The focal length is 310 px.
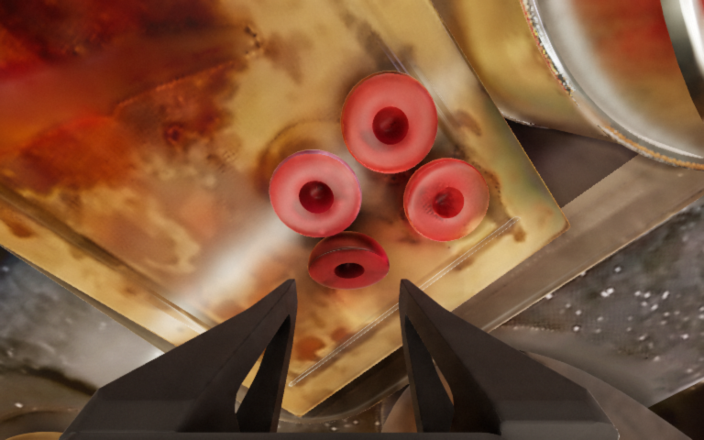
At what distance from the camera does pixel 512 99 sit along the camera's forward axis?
11.6 cm

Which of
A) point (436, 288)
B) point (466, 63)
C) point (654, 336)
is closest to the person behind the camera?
point (466, 63)

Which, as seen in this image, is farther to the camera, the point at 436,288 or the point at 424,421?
the point at 436,288

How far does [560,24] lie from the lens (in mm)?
67

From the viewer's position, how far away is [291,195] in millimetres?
115

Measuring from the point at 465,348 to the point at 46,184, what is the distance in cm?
16.1

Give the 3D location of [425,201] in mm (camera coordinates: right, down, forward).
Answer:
(29, -7, 121)

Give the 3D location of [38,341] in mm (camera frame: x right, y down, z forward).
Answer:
(-197, 76, 193)

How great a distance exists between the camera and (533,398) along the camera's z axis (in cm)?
5.1

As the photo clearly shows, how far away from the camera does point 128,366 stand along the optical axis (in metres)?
0.20

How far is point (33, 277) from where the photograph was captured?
6.93 inches

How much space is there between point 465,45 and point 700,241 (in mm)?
204

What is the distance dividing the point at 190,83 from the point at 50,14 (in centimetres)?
4.4

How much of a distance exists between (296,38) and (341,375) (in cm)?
17.3

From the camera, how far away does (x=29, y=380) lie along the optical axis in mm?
205

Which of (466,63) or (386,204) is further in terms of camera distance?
(386,204)

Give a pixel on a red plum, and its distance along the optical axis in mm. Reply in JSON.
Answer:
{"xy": [312, 209], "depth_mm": 121}

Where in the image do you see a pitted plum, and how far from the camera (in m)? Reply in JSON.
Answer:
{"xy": [346, 264], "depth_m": 0.140}

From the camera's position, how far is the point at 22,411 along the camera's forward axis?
8.44 inches
